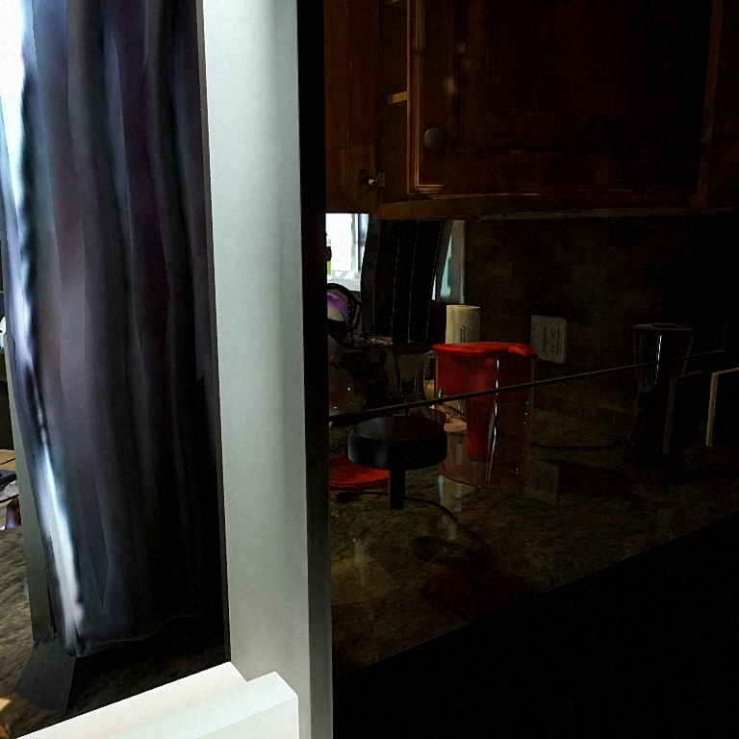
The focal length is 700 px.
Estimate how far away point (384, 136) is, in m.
1.76
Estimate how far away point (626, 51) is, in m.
0.99
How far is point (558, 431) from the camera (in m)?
1.66
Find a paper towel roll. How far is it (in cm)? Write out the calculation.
Location: (464, 317)
Edges: (446, 324), (480, 324)
Apparent span = 480 - 446 = 34 px
Actual span ≈ 8.3 cm
Distance from the camera = focal length · actual span / apparent span = 700 · 8.3 / 34 = 170.9 cm
